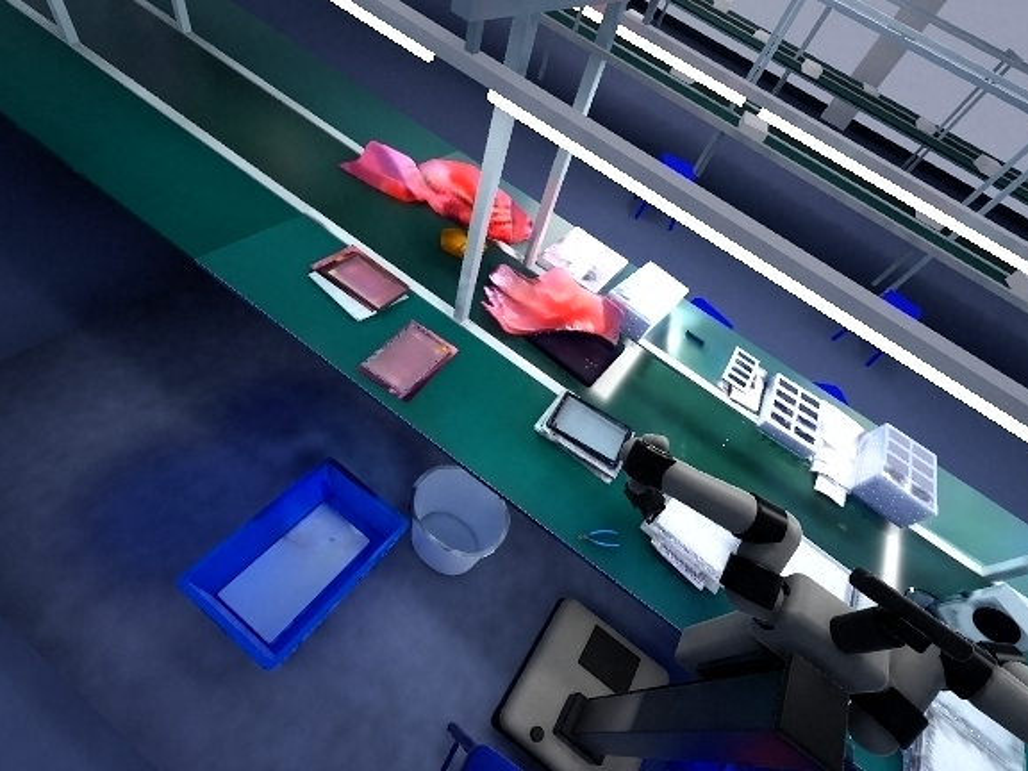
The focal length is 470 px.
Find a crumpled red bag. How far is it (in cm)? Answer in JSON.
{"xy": [530, 309], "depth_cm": 170.3}
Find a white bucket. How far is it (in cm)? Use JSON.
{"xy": [443, 505], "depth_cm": 195.9}
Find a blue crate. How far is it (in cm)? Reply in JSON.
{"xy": [261, 538], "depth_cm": 164.3}
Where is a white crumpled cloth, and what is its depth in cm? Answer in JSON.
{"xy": [843, 441], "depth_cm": 184.2}
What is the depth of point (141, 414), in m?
1.87
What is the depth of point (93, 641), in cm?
144.2
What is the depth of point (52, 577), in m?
1.50
